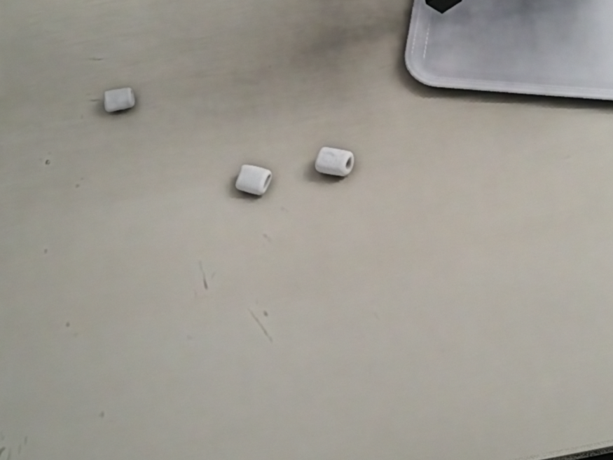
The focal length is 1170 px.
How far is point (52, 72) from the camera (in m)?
1.031
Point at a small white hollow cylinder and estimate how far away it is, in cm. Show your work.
Pixel: (122, 102)
Edge pixels: (104, 101), (134, 96)
Size in the image = sqrt((134 - 104)^2 + (101 - 96)^2) = 30 px
Actual size ≈ 2.6 cm
Distance = focal length * actual size / size in the image = 1170 * 2.6 / 30 = 101.4 cm
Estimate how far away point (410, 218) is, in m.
0.914
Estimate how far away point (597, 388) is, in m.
0.827
